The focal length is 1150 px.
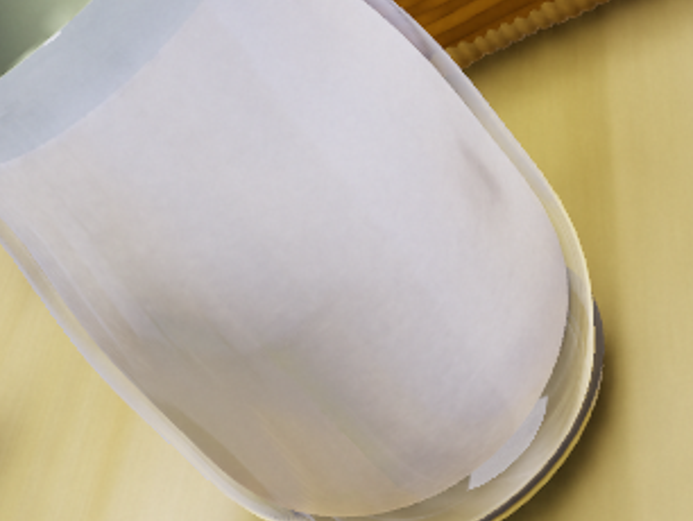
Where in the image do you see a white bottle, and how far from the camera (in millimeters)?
(451, 309), 127 millimeters

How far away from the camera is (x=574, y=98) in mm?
203

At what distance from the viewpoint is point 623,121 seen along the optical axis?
7.52 inches

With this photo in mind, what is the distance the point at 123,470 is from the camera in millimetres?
207

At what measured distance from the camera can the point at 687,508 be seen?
137 mm
